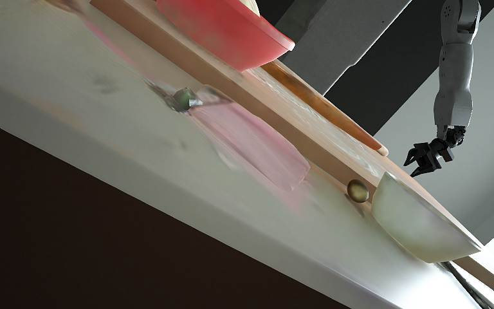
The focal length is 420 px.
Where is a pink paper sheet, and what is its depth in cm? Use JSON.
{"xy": [260, 144], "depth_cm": 30.5}
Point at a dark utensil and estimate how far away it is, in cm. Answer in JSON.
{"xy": [448, 265], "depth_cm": 43.1}
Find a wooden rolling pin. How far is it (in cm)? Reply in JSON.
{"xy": [323, 108], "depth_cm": 68.6}
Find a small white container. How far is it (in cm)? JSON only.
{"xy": [444, 246], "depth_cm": 35.9}
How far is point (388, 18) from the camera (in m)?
1.057
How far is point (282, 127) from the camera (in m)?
0.388
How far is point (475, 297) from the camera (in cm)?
39.9
